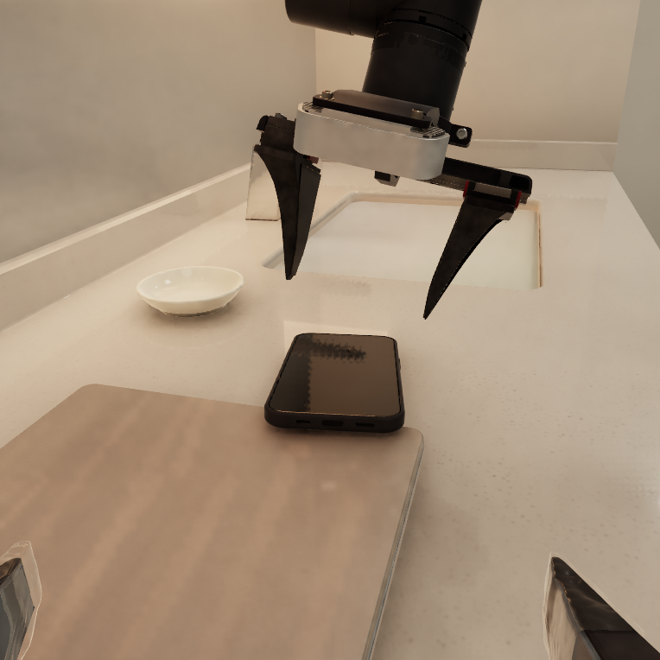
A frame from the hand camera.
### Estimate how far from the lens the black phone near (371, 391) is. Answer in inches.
It's about 15.2 in away.

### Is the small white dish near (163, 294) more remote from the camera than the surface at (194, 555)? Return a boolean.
true

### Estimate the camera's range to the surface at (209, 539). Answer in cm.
About 28.0 cm.

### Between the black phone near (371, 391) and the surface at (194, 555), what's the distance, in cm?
Approximately 15.4 cm.

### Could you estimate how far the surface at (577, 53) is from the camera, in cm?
Around 117.1 cm.

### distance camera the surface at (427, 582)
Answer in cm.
It's roughly 28.6 cm from the lens.

